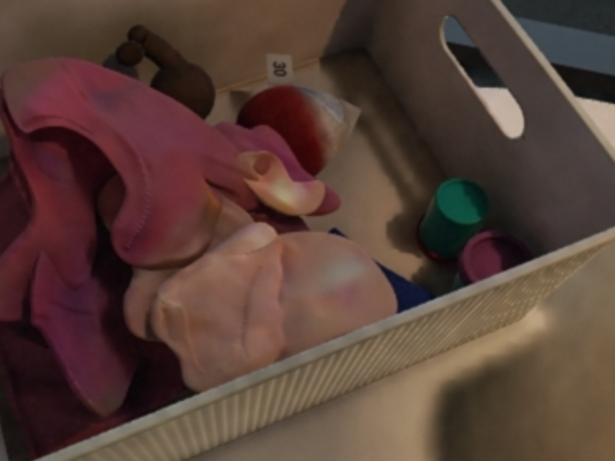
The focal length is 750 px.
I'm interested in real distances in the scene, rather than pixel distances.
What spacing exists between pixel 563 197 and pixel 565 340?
12.2 cm

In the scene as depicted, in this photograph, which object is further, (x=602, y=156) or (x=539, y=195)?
(x=539, y=195)

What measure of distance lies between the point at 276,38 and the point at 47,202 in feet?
0.848

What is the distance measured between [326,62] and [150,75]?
156 mm

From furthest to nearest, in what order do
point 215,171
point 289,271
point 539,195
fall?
point 539,195 → point 215,171 → point 289,271

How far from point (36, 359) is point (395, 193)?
28.3cm

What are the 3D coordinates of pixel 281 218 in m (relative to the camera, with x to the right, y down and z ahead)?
(-0.016, -0.008, 0.456)

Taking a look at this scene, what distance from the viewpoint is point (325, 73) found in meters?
0.625

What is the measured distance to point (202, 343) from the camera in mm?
377

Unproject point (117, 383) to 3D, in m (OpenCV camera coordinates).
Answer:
(-0.104, 0.084, 0.409)

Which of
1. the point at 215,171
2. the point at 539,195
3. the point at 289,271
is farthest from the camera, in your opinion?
the point at 539,195

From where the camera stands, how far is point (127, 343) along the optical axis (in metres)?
0.432

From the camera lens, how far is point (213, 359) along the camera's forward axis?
370mm

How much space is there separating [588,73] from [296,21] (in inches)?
63.92

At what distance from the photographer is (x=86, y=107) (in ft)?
1.368

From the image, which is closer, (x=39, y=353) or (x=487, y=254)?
(x=39, y=353)

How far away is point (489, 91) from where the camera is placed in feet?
2.071

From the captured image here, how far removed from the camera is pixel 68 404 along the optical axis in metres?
0.436

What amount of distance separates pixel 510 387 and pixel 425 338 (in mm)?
104

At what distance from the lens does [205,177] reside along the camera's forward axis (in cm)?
43.4

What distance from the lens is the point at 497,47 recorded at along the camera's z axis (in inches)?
18.50

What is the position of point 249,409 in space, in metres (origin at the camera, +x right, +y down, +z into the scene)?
(-0.033, 0.098, 0.416)
